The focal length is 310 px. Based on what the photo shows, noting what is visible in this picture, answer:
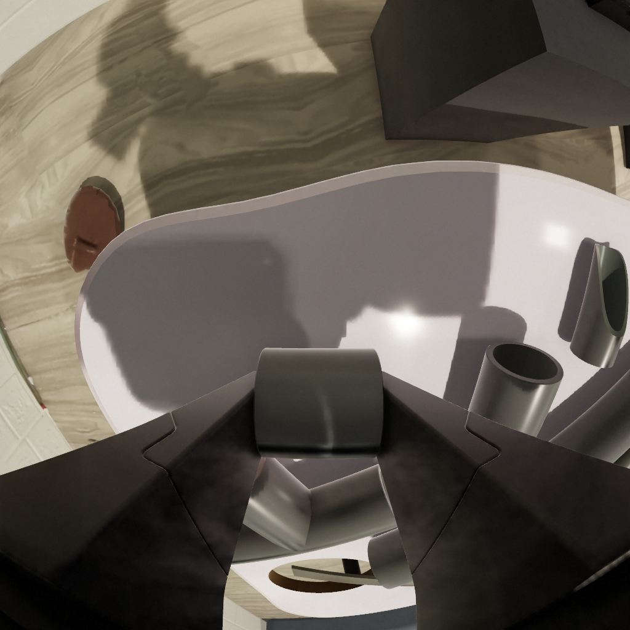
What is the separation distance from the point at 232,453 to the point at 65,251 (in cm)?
42.8

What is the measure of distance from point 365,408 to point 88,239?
0.386 m

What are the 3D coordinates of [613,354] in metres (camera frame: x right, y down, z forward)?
(0.119, 0.016, 0.085)

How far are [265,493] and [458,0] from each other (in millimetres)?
259

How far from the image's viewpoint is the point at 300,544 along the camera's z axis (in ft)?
0.352

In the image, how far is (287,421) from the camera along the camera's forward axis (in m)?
0.064

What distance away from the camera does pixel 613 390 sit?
0.113 meters

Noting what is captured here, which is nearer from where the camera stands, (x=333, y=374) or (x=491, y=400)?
(x=333, y=374)

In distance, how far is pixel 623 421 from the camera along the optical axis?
97 mm

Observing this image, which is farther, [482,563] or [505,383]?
[505,383]

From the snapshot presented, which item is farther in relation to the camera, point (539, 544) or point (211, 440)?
point (211, 440)

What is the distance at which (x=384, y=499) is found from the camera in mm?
103

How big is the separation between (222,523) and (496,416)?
0.089m

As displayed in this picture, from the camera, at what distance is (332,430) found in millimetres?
64

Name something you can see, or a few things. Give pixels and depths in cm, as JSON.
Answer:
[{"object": "taped metal bar", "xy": [300, 573], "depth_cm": 19.4}, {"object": "small grey pipe ring", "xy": [323, 388], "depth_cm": 6.6}, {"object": "short grey pipe", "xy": [601, 299], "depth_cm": 8.5}]

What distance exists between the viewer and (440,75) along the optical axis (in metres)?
0.154

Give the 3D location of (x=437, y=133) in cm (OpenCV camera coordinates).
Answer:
(12.7, -19.0, 27.3)

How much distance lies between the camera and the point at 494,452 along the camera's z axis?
34 millimetres
